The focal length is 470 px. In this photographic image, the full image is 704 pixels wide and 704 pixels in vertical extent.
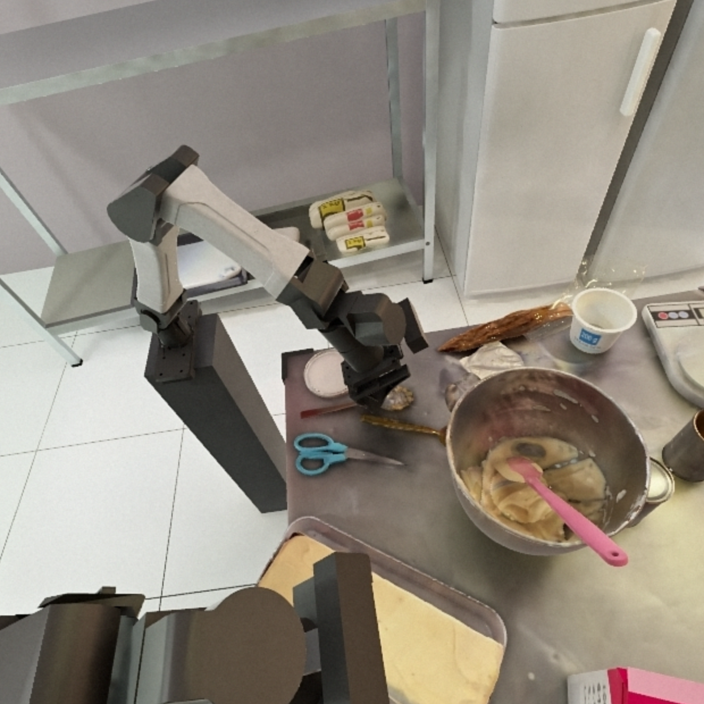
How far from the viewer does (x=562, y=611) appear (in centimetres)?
60.3

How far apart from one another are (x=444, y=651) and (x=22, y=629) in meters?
0.451

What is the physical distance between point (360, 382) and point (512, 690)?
1.418 ft

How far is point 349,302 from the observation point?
62.8 centimetres

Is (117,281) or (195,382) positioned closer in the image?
(195,382)

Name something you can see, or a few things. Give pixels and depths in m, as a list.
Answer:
- pink silicone spatula (518, 471): 0.631 m
- steel mixing bowl (592, 472): 0.627 m
- gold spoon (443, 434): 0.767 m
- light blue scissors (328, 457): 0.760 m
- empty white plastic tub (605, 312): 0.834 m

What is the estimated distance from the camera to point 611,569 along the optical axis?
625mm

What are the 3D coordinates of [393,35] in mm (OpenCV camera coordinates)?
(158, -1208, 1787)

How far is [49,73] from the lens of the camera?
4.178 ft

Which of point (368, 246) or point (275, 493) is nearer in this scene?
point (275, 493)

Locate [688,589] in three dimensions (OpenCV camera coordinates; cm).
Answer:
(43.4, 30.7, 60.1)

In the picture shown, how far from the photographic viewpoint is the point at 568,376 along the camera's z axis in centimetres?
59.2

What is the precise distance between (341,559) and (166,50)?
1.456 metres

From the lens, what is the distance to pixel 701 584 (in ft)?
1.978

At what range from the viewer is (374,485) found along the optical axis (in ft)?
2.403

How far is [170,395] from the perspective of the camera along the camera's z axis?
3.235ft

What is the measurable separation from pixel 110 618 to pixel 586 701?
1.606 ft

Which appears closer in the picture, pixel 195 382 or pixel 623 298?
pixel 623 298
